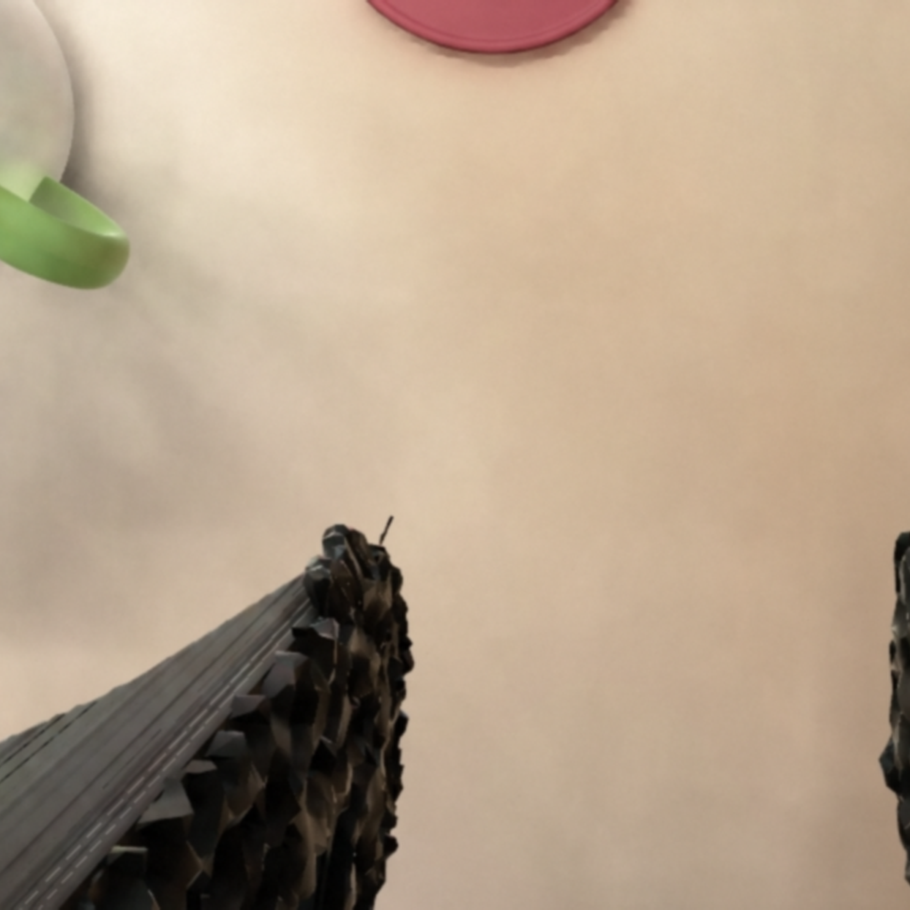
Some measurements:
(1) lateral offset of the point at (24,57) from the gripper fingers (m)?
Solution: left 0.126
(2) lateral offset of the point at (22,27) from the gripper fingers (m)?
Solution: left 0.128
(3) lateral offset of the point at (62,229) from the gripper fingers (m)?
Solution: left 0.109
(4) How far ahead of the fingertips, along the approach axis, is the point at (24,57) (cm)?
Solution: 21.6
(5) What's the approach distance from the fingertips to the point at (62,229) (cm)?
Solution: 17.7
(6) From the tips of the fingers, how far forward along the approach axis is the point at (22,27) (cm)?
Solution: 22.2
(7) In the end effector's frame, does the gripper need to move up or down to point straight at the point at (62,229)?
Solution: down
